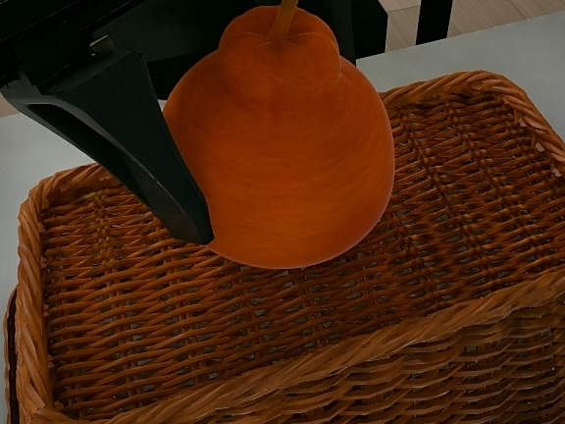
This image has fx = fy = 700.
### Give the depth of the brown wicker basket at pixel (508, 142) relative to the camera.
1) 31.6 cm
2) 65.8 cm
1

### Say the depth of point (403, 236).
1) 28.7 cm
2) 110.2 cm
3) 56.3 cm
1

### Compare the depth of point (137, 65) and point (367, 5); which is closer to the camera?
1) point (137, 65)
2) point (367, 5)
1

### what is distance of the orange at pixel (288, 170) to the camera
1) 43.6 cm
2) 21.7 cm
2

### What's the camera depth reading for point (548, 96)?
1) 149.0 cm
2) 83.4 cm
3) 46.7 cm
3

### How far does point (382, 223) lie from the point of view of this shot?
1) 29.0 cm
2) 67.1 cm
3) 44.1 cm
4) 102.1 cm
1

